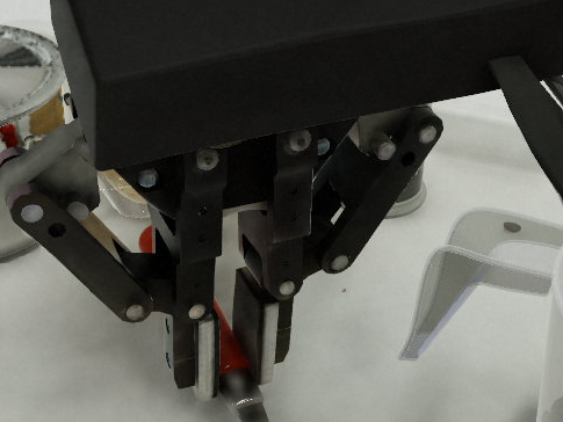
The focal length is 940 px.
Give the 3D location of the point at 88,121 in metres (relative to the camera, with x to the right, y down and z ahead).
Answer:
(-0.028, -0.013, 0.136)

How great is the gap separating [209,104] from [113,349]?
0.750 feet

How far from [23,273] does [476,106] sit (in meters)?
0.226

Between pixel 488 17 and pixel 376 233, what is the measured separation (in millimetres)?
272

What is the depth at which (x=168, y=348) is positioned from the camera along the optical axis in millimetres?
301

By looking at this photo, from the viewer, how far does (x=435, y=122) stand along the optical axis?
277 mm

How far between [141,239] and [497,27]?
0.237m

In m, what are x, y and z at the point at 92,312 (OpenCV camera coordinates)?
(-0.074, 0.040, 0.366)

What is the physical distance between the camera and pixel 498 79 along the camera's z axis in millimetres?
156

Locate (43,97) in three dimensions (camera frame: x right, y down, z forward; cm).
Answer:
(-9.3, -4.4, 36.4)

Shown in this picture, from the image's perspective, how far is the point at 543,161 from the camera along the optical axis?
15.6 cm

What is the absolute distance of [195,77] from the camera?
0.132m

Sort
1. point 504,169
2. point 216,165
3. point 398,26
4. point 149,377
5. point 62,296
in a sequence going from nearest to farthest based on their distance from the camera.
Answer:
point 398,26
point 216,165
point 149,377
point 62,296
point 504,169

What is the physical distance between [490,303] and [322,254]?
0.117 metres

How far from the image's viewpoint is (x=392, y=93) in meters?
0.154

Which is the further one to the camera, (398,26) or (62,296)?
(62,296)

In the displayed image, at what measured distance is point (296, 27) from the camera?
13.6 centimetres

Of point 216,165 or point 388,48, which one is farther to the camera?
point 216,165

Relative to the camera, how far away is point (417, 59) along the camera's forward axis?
149mm

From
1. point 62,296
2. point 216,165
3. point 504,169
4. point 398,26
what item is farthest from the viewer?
point 504,169

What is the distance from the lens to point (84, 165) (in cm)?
24.5

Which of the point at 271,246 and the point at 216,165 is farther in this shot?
the point at 271,246

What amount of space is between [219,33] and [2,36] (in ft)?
1.008
